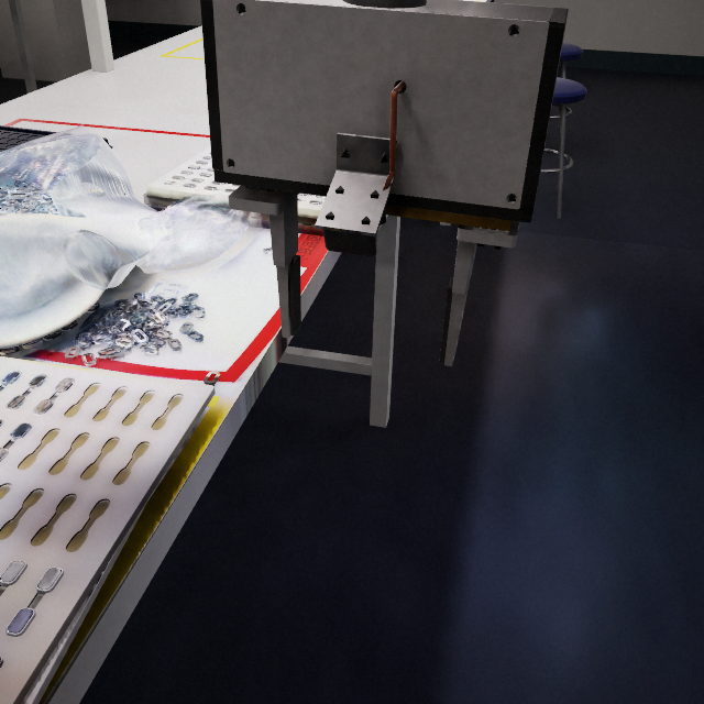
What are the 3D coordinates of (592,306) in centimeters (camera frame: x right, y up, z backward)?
(72.6, 13.8, -226.5)

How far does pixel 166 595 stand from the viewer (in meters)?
1.323

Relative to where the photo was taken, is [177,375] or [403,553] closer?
[177,375]

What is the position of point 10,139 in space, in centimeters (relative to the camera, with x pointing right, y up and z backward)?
(-47.3, 29.5, -104.0)

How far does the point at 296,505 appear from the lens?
1.520 meters

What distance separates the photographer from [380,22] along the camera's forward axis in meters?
0.307

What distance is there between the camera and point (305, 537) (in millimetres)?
1446

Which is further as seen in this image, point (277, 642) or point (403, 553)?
point (403, 553)

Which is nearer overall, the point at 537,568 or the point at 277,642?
the point at 277,642

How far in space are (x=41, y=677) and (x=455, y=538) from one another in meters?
1.183

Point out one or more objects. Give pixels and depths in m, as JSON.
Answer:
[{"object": "flat rectangular slab", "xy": [47, 673], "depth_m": 0.340}, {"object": "crumpled plastic bag", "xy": [180, 248], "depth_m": 0.708}]

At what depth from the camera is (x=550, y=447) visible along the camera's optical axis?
5.553 ft

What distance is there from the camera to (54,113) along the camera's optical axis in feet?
3.923

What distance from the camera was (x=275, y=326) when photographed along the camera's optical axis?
2.098 ft

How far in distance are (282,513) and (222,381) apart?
0.981 meters

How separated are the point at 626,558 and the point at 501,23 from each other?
4.325ft

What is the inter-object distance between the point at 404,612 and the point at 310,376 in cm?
75.1

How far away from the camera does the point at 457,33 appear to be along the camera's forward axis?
0.987 ft
